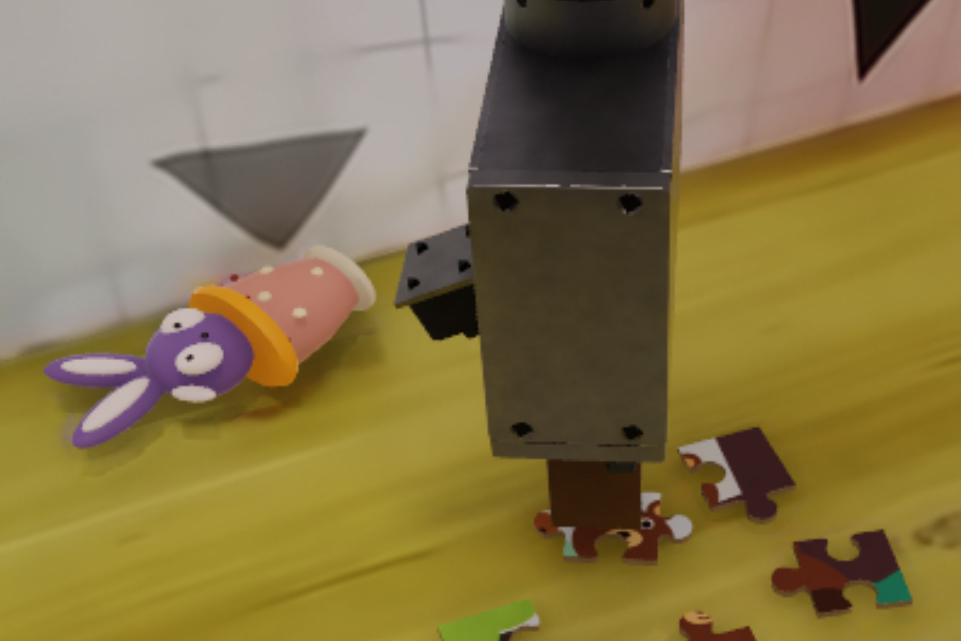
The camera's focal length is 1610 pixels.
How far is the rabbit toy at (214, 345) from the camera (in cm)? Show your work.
Actual span: about 10.3 cm
Endpoints: (90, 388), (373, 291)
Span in the image = sqrt((373 - 90)^2 + (388 - 291)^2) = 299 px
Depth = focal length * actual span / span in the image = 1610 * 10.3 / 299 = 55.5 cm
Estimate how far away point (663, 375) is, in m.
0.37
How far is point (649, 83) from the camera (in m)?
0.37
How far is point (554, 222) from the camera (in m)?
0.35
